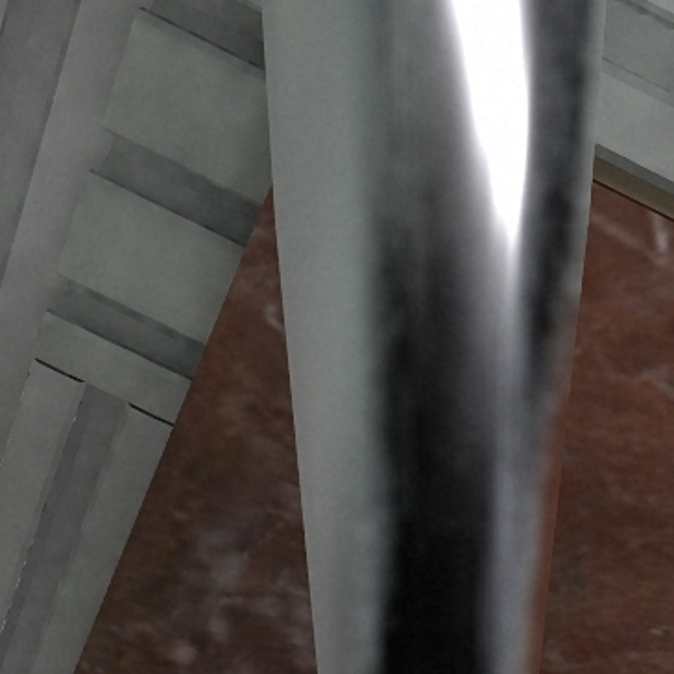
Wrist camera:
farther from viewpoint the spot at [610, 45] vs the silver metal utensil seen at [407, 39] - The spot at [610, 45]
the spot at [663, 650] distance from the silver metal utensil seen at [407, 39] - 15.6 centimeters
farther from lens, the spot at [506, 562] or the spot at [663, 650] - The spot at [663, 650]
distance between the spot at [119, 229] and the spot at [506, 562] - 12.7 centimeters
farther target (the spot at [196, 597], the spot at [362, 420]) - The spot at [196, 597]
